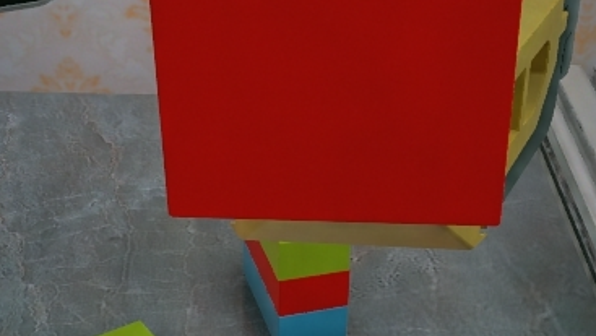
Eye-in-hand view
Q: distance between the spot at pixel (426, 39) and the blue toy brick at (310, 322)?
About 379 millimetres
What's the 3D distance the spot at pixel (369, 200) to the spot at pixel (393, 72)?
About 13 millimetres
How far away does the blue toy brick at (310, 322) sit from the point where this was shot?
About 461 millimetres
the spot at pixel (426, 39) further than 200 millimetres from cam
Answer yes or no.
No
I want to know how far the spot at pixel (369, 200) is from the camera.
About 99 millimetres
